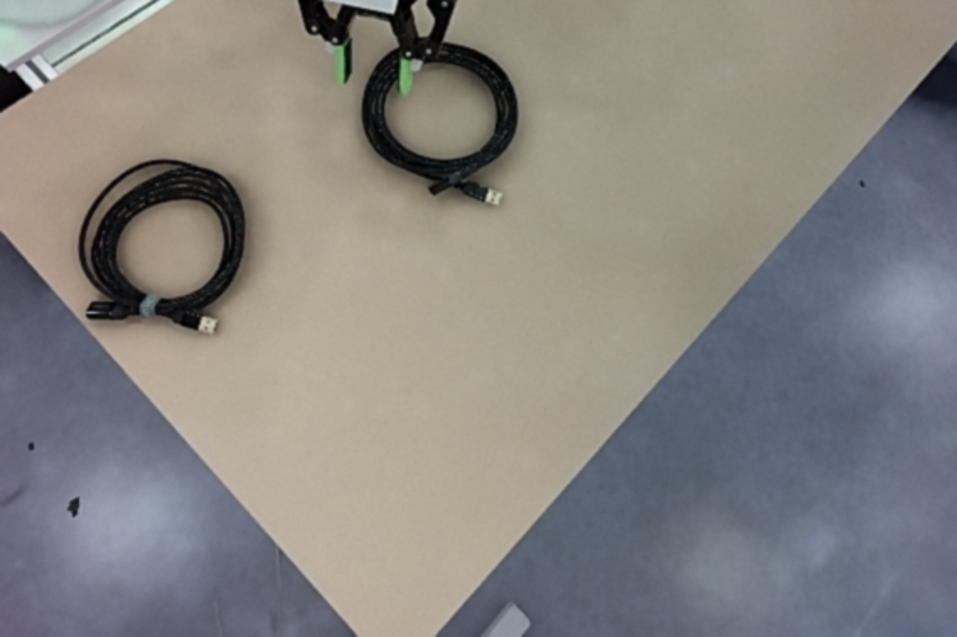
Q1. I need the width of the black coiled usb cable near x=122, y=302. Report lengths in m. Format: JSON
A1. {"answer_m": 0.138}

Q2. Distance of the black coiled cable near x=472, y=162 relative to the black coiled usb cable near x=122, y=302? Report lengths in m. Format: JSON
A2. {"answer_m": 0.321}

